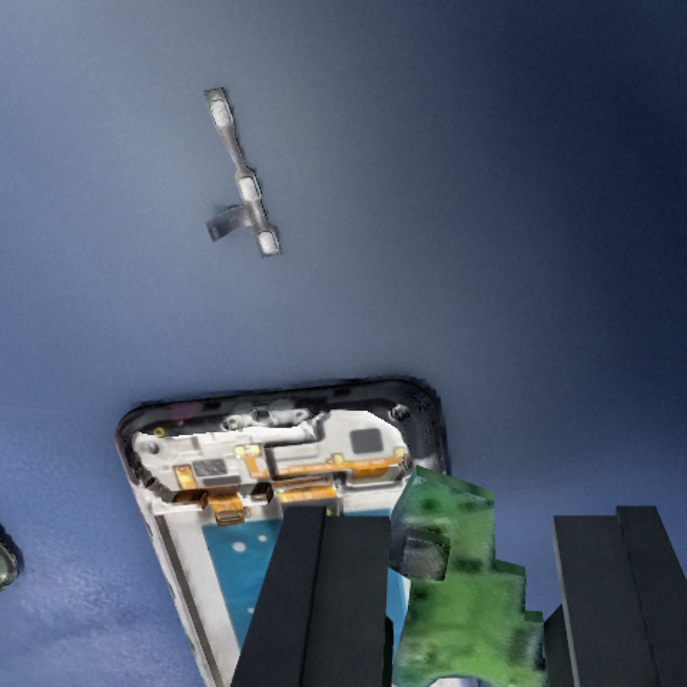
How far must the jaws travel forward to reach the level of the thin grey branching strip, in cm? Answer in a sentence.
The thin grey branching strip is 8.7 centimeters ahead.
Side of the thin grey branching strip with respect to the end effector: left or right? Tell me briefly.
Left, as far as I can tell.
